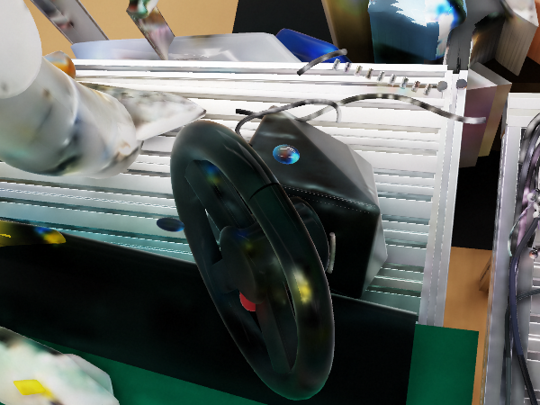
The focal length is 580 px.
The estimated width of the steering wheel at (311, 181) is 24.0 cm.
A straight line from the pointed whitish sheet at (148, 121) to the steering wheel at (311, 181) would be 29.3 cm long.
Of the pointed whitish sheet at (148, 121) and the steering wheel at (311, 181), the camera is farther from the pointed whitish sheet.
